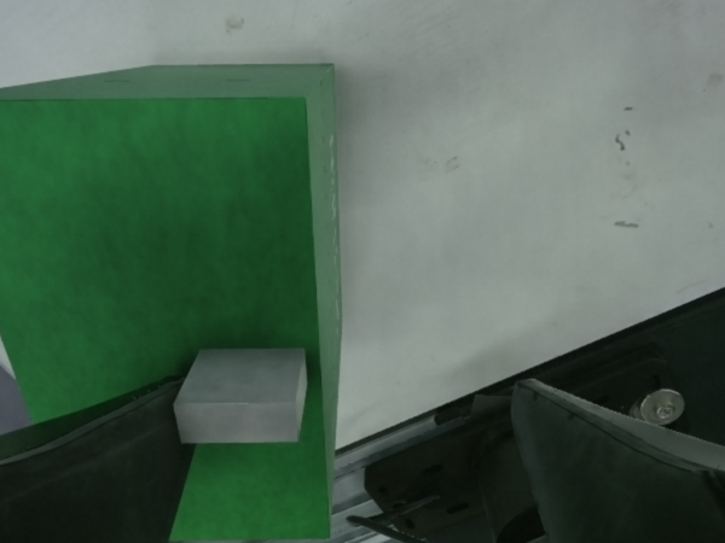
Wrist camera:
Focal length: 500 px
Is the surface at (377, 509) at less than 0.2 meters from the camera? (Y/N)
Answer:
N
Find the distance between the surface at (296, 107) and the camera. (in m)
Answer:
0.11 meters
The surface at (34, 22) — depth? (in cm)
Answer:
22 centimeters
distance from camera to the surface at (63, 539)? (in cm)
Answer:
8 centimeters
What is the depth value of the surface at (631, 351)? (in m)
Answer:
0.30 meters
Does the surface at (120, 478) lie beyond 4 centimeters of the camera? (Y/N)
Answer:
Y
